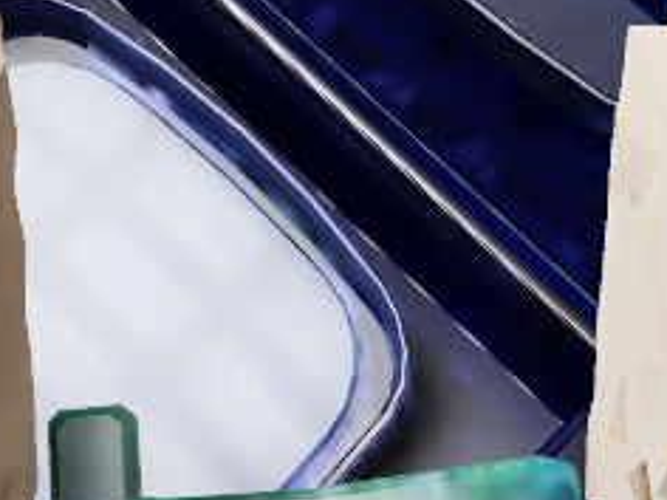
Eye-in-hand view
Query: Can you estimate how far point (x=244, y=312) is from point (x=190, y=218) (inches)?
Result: My estimate is 0.3in.
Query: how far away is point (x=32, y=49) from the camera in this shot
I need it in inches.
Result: It's roughly 5.1in from the lens.
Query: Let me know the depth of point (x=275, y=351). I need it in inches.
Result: The depth is 4.7in.
